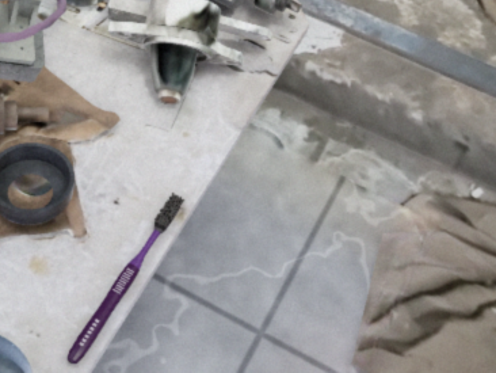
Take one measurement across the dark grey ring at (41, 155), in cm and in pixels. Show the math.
Physical size ≈ 7.8 cm
Edge pixels: (30, 142), (30, 225)
Apparent size = 225 − 142 = 83 px
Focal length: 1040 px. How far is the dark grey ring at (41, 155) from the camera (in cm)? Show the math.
Distance = focal length × physical size ÷ apparent size = 1040 × 7.8 ÷ 83 = 97.7 cm
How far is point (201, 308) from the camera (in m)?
1.407
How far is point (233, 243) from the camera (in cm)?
148.3
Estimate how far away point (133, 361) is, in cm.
134.3
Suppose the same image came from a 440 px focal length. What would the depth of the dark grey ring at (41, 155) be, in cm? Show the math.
Distance = focal length × physical size ÷ apparent size = 440 × 7.8 ÷ 83 = 41.3 cm
